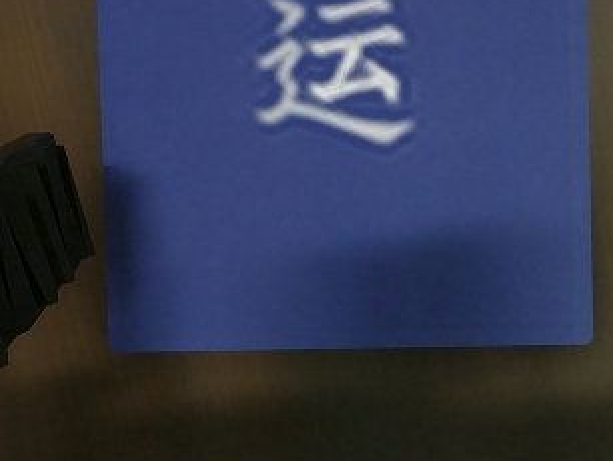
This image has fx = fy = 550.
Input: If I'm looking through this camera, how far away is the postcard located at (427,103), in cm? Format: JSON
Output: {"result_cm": 10.1}
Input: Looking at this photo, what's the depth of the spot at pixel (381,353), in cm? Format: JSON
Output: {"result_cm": 10.9}
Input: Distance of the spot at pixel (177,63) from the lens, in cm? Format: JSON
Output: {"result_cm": 10.6}
